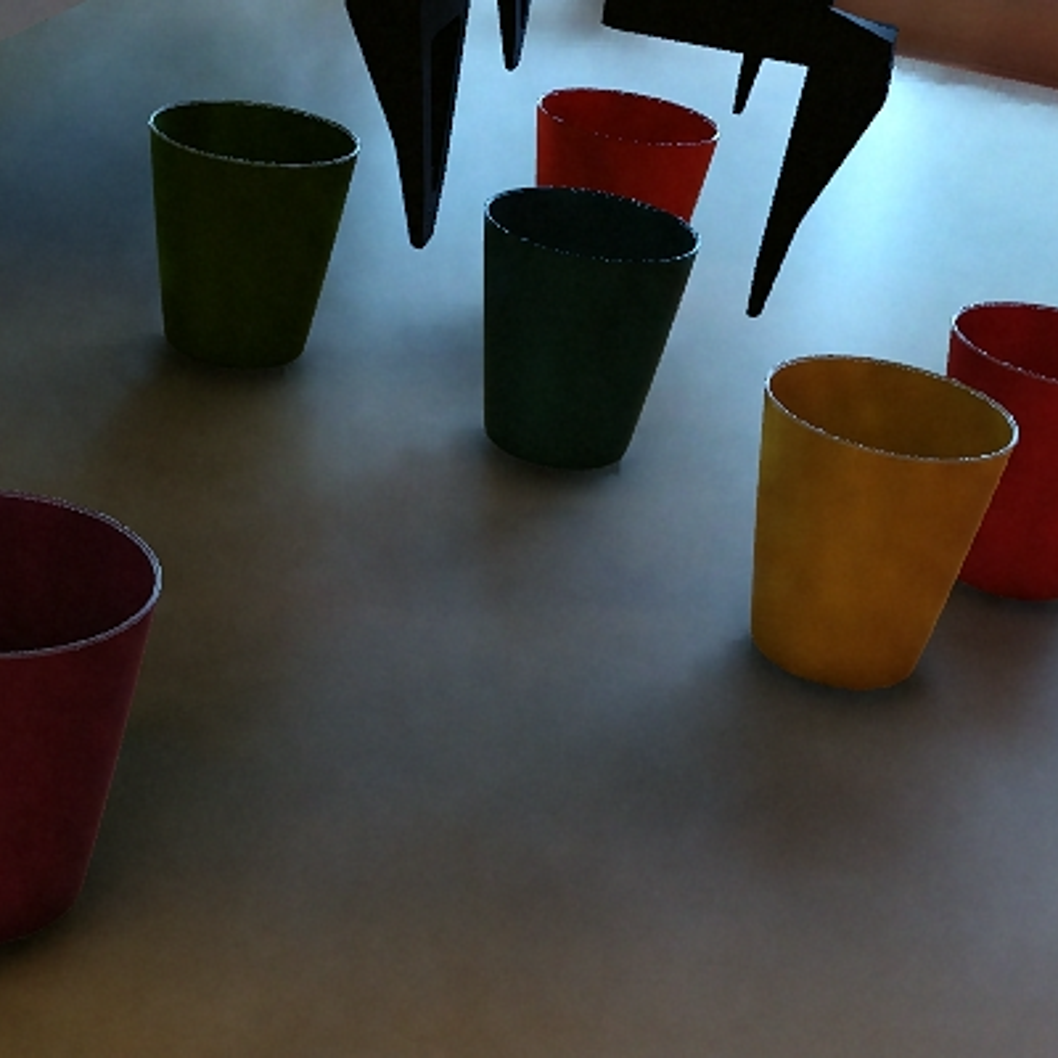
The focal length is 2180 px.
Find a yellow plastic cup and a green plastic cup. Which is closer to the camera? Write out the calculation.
Yellow plastic cup: at (839, 466), depth: about 63.3 cm
Green plastic cup: at (284, 199), depth: about 78.6 cm
Depths: 63.3 < 78.6
Closer: yellow plastic cup
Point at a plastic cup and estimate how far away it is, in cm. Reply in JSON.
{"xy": [38, 675], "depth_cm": 45.8}
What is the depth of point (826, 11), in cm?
52.4
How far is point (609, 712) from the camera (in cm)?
64.1
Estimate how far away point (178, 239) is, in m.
0.800
